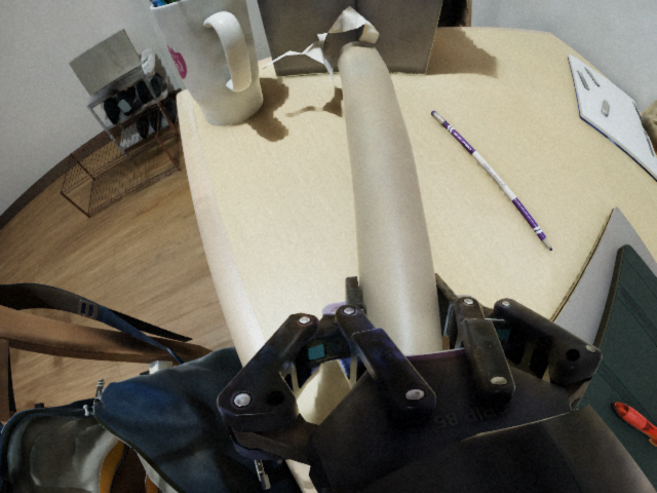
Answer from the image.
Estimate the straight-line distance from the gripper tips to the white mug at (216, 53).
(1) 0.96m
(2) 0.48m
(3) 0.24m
3
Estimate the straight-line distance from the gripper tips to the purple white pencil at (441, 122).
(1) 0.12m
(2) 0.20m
2
